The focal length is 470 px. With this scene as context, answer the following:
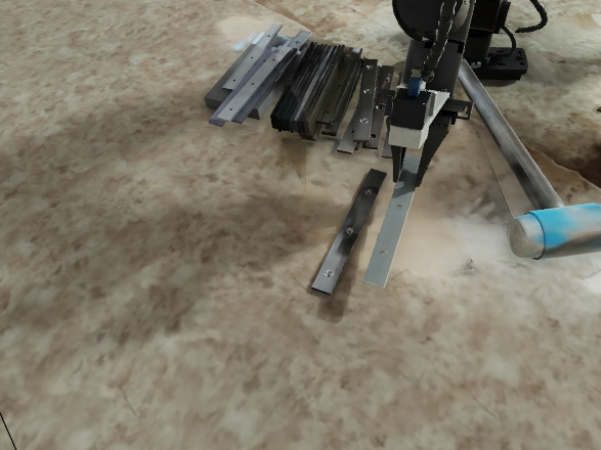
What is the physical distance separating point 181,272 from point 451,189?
1.092 feet

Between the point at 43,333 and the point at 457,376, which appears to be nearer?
the point at 457,376

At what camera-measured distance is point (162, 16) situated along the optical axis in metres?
0.899

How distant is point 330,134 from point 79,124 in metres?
0.384

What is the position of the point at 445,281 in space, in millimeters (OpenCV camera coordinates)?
(152, 59, 498)

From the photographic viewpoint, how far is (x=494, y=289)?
0.488 m

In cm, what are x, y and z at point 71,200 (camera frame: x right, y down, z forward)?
(-30.0, -3.2, 61.6)

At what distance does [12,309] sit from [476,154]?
0.579 m

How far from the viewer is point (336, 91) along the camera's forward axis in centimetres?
69.1

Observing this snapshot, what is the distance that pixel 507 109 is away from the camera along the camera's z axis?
806 mm

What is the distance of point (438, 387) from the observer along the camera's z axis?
433 millimetres

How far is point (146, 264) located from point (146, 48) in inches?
18.55

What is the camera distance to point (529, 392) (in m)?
0.424

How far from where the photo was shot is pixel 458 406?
1.384 ft

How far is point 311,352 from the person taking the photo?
18.23 inches

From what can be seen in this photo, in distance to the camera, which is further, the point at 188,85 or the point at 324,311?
the point at 188,85

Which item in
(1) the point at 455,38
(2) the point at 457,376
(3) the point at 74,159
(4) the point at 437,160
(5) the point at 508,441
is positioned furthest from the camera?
(3) the point at 74,159
